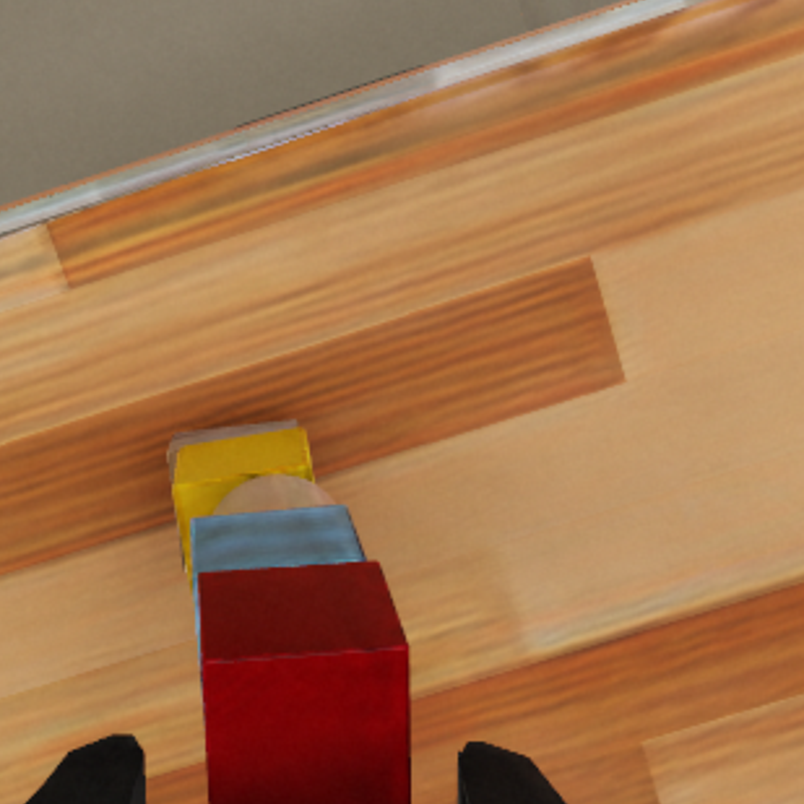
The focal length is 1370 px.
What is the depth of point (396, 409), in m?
0.323
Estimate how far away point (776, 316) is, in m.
0.319
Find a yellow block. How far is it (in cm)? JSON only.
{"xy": [217, 459], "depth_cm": 29.3}
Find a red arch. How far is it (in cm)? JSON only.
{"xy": [303, 696], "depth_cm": 19.4}
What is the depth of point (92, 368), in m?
0.321
